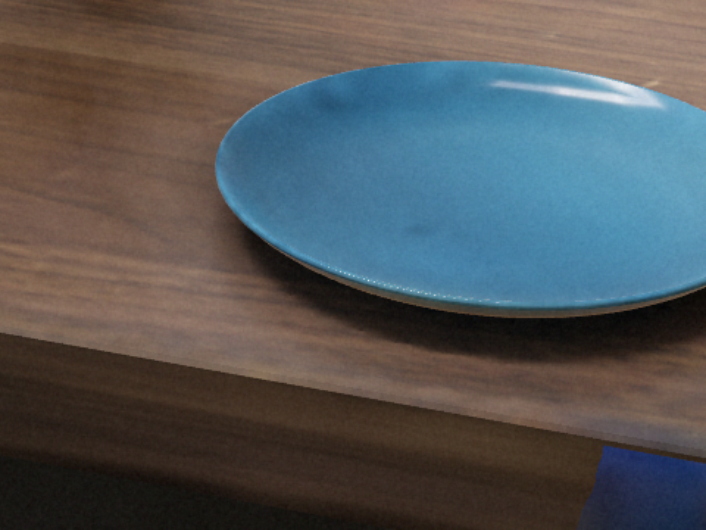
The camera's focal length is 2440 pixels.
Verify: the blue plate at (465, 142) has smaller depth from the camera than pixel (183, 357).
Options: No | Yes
No

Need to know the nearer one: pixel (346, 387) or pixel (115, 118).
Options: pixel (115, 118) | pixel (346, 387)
pixel (346, 387)

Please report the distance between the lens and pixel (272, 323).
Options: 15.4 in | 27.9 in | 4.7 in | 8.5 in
15.4 in

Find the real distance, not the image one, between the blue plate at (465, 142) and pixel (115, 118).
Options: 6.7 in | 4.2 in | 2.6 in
2.6 in

